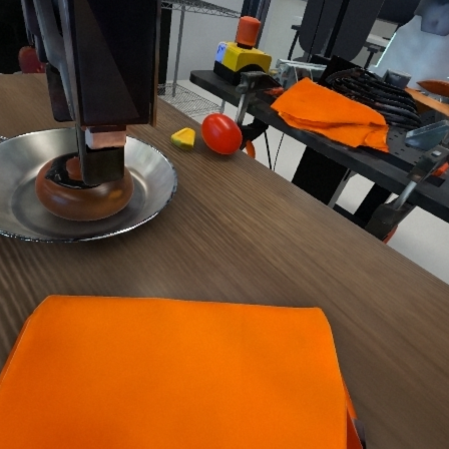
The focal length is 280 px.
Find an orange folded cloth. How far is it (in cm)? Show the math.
Location: (366, 123)
Opposite edges: (282, 93), (385, 143)
Span in the image = sqrt((385 - 282)^2 + (143 - 93)^2) = 114 px
Real span: about 16.8 cm
Depth = focal length * real span / span in the image = 280 * 16.8 / 114 = 41.3 cm
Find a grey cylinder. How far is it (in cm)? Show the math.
Location: (389, 77)
Opposite edges: (384, 74), (408, 82)
Span in the image = sqrt((408 - 384)^2 + (82 - 74)^2) = 25 px
Real span: about 4.0 cm
Depth = focal length * real span / span in the image = 280 * 4.0 / 25 = 44.8 cm
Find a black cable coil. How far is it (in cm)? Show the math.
Location: (375, 85)
Opposite edges: (338, 72), (421, 122)
Span in the image = sqrt((421 - 338)^2 + (122 - 72)^2) = 97 px
Real span: about 15.6 cm
Depth = focal length * real span / span in the image = 280 * 15.6 / 97 = 45.0 cm
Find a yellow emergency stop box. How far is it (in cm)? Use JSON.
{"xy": [235, 54], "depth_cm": 49.3}
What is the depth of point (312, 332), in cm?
14.9
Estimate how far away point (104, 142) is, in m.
0.134
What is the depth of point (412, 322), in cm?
18.8
